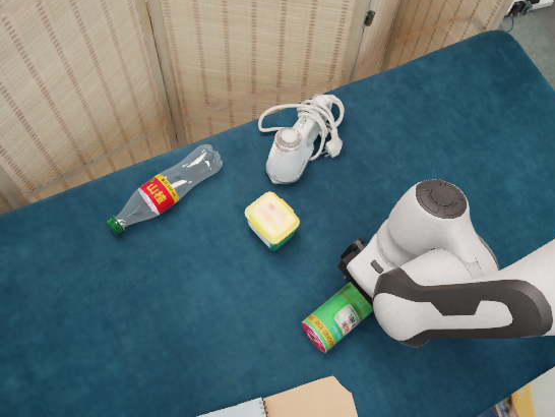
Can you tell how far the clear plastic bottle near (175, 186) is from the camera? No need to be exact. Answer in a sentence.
The clear plastic bottle near (175, 186) sits about 102 cm away.
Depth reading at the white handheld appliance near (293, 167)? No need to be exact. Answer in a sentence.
That's 107 cm.
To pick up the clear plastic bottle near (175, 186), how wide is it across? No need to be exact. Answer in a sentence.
It measures about 6 cm.
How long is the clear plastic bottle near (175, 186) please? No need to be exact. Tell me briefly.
Estimated 22 cm.
